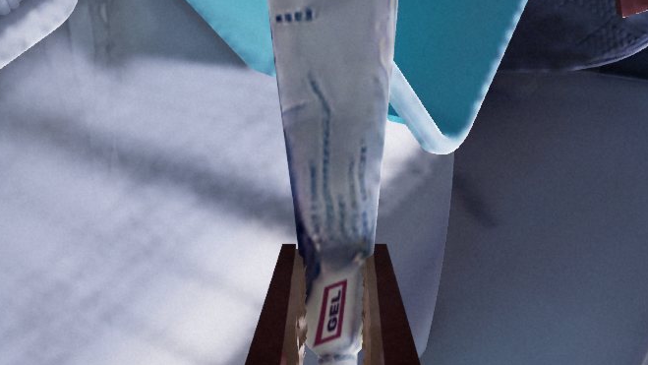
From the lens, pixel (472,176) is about 117.9 cm away.
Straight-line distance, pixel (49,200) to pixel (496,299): 66.6 cm.
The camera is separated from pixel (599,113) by 123.3 cm.
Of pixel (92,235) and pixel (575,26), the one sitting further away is pixel (575,26).
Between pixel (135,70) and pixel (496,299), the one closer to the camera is pixel (135,70).
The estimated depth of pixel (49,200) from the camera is 45.8 cm.
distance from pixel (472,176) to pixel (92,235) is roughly 78.7 cm
